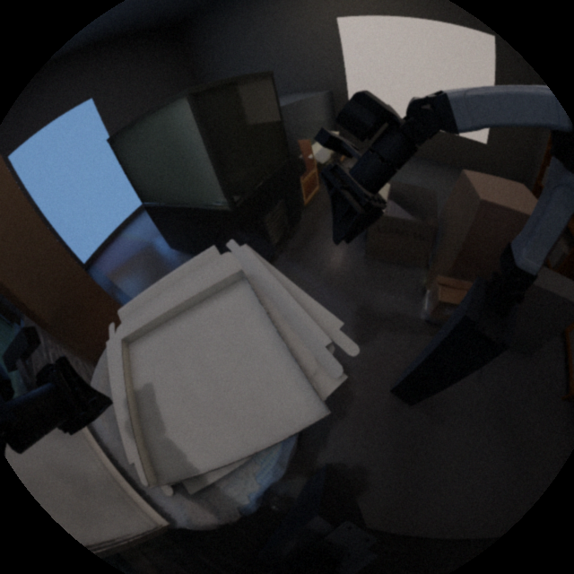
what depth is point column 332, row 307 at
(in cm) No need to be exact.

Approx. 135 centimeters

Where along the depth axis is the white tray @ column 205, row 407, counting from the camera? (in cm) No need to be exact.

Approx. 36 centimeters

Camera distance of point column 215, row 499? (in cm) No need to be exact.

Approx. 26 centimeters

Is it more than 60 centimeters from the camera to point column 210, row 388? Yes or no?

No

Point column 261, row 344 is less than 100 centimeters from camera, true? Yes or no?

Yes

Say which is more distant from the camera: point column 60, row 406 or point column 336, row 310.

Point column 336, row 310

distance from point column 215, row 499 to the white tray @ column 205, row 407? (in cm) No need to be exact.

Approx. 18 centimeters

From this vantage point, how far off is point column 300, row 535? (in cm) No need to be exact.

Approx. 20 centimeters

